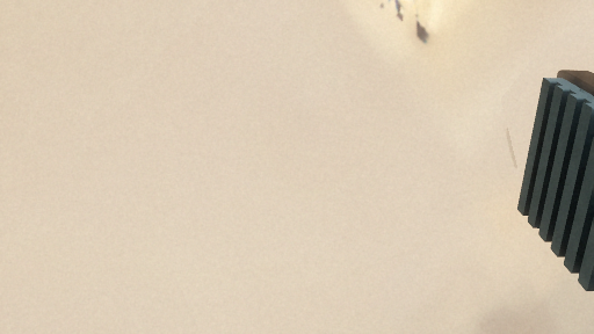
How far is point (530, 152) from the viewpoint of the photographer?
0.10 metres

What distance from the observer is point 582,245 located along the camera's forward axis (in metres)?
0.08

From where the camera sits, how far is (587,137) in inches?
3.24

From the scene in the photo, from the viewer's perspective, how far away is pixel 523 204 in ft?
0.33

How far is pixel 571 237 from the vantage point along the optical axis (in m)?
0.09

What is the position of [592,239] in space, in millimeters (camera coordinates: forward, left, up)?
(80, -37, -9)

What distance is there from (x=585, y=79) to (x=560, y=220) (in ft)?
0.07

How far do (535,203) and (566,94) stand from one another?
18 mm

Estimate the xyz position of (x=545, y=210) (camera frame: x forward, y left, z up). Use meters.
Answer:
(0.093, -0.036, -0.006)

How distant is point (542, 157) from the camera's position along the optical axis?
94 millimetres

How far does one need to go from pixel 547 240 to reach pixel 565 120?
1.8 centimetres

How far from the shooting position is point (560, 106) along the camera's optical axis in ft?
0.29

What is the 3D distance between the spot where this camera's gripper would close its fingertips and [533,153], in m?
0.05

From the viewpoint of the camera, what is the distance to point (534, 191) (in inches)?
3.82

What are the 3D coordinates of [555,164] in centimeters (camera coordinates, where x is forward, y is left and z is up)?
(9.0, -3.7, 0.0)

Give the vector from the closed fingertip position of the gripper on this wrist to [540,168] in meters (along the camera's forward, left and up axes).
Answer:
(-0.015, -0.044, -0.010)

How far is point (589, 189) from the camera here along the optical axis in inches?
3.19

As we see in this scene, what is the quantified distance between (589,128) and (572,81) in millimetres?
13
